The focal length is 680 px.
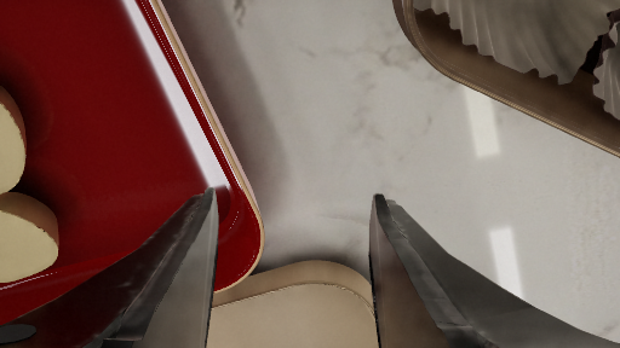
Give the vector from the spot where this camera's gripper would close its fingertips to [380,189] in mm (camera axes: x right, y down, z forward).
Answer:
(29, 2, 93)

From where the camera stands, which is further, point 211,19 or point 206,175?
point 206,175

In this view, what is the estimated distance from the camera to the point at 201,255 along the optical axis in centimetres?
12.8

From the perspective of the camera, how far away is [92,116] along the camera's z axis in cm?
22.3

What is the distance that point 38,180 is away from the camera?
239 mm

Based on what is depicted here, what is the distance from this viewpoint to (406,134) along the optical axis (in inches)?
8.89

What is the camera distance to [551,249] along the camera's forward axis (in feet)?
0.827

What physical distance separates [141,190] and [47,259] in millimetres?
41

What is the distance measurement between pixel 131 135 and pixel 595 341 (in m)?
0.179

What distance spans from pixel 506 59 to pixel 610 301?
135mm

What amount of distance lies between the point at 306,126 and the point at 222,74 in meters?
0.033

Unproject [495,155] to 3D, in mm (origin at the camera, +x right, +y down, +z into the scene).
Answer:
(63, -6, 229)

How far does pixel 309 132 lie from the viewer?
22.7cm

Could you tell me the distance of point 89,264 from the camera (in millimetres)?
261

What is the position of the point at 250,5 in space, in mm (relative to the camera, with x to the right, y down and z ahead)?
(-18, -50, 202)

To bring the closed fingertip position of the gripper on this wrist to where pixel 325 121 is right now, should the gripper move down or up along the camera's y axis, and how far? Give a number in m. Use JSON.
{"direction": "up", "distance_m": 0.021}

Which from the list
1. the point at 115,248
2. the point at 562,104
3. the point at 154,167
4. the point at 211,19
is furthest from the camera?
the point at 115,248

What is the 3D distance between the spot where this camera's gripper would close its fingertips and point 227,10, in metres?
0.081

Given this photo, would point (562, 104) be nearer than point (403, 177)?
Yes

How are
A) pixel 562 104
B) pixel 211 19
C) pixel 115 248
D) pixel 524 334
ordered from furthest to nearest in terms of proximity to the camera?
1. pixel 115 248
2. pixel 211 19
3. pixel 562 104
4. pixel 524 334

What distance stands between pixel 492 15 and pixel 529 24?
0.44 inches

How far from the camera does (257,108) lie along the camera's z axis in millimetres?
222

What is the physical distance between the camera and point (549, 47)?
18.6cm

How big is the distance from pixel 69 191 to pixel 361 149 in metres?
0.104

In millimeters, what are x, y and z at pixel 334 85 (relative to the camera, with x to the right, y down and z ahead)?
(8, -28, 216)

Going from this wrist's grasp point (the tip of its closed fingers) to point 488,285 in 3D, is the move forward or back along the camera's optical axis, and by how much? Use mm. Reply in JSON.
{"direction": "back", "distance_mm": 48}

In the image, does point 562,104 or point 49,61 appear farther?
point 49,61
